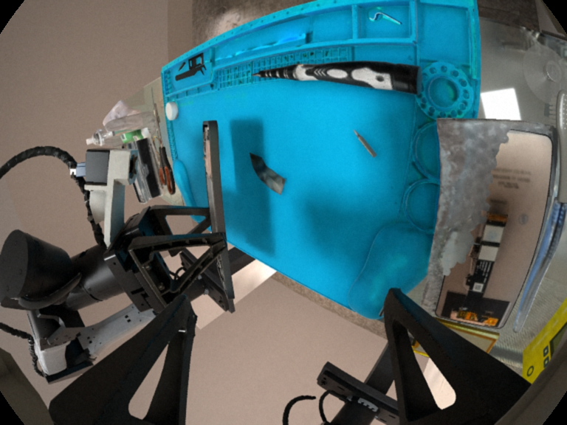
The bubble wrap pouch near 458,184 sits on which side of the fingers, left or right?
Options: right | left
right
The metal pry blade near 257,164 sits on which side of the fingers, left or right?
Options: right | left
left
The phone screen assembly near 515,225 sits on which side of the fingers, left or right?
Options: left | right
right
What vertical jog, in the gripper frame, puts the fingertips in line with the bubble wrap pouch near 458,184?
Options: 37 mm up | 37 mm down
37 mm up
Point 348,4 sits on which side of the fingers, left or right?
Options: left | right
right
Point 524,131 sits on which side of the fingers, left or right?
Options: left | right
right
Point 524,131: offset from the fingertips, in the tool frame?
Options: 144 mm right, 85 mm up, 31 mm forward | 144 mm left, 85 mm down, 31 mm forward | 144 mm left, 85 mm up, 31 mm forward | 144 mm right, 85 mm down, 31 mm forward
144 mm right, 85 mm up, 31 mm forward
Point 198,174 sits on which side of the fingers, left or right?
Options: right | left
left
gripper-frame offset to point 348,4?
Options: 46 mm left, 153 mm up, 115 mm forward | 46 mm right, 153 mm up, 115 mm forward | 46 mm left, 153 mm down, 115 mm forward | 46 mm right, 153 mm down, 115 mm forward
46 mm right, 153 mm up, 115 mm forward
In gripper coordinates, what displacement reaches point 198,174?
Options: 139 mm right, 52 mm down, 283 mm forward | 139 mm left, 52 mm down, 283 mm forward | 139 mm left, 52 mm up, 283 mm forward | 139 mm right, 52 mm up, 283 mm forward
139 mm left, 52 mm down, 283 mm forward
